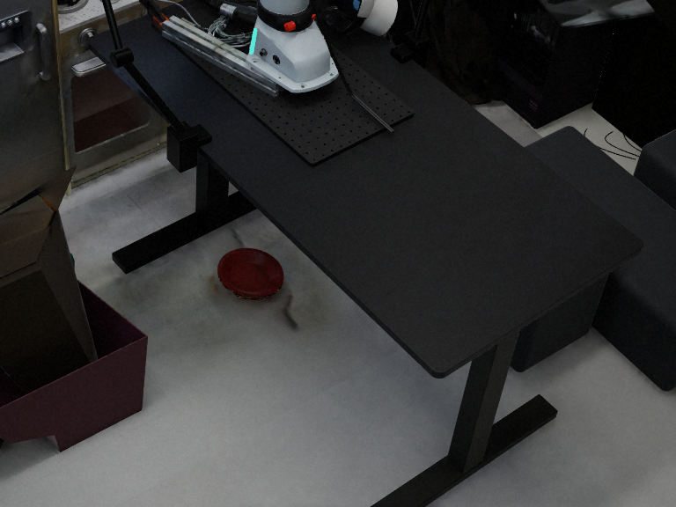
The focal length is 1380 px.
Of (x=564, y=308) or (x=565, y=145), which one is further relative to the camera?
(x=565, y=145)

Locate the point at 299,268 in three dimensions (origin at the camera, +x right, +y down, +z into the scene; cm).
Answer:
(-10.4, 3.9, 373.6)

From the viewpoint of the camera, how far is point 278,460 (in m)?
3.299

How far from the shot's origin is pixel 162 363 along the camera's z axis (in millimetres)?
3468

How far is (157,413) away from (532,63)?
5.297ft

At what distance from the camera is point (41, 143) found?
3660 mm

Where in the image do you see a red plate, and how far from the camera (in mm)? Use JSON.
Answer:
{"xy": [248, 276], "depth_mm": 3664}

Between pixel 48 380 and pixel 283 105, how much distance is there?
83.3 cm

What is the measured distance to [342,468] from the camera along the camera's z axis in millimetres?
3300

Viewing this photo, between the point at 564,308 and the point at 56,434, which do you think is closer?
the point at 56,434

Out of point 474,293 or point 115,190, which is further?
point 115,190

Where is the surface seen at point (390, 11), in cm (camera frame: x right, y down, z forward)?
(12.2, -56.2, 321.4)

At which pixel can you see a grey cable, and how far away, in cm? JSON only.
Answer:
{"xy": [231, 40], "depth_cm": 319.9}

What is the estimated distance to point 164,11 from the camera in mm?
3307

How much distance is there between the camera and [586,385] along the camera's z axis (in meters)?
3.544

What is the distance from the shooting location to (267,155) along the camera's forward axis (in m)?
2.990

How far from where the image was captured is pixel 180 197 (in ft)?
12.731

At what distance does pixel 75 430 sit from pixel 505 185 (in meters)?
1.156

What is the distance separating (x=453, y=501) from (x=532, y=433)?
29.8cm
